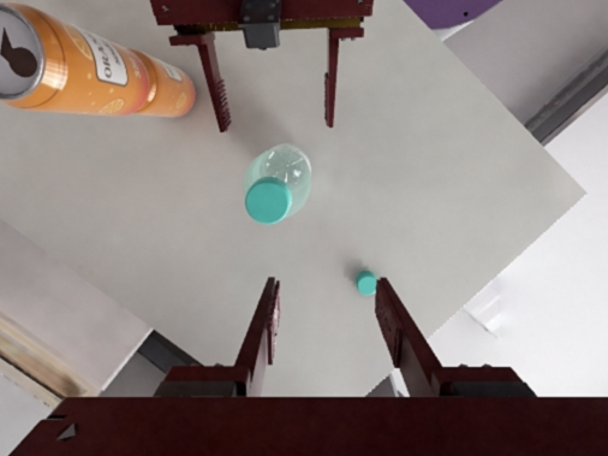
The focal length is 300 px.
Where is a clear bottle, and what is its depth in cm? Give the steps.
Location: (293, 169)
Edges: (252, 161), (309, 191)
Span in the image = sqrt((309 - 252)^2 + (191 - 161)^2) = 64 px
True span: about 5.7 cm
Distance = focal length * true span / span in the image = 300 * 5.7 / 64 = 26.7 cm
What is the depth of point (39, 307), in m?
0.510
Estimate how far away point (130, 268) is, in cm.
46.1
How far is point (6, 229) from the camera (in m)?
0.577
